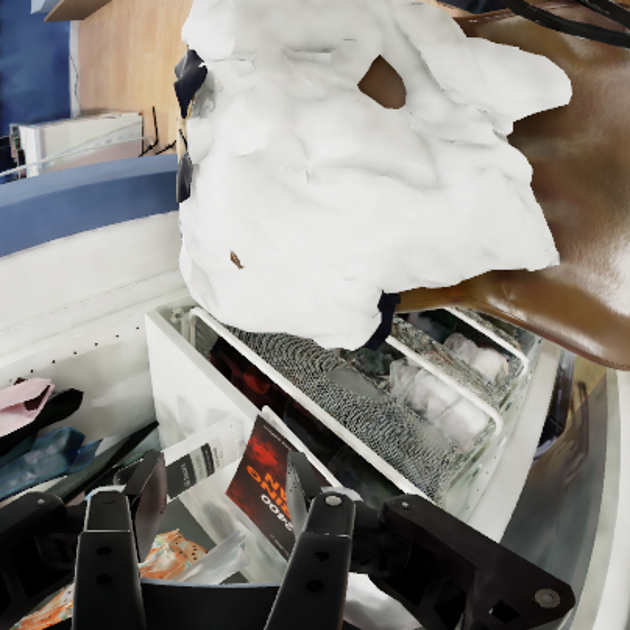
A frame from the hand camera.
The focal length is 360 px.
Query: Depth reading at the blue tie near (49,460)?
Options: 337 mm | 202 mm
Result: 337 mm
Query: distance camera the white shirt near (384,198)
Options: 194 mm | 391 mm
Result: 391 mm
Query: Estimate the camera's range to the mesh drawer near (409,487).
Options: 490 mm | 310 mm
Result: 310 mm
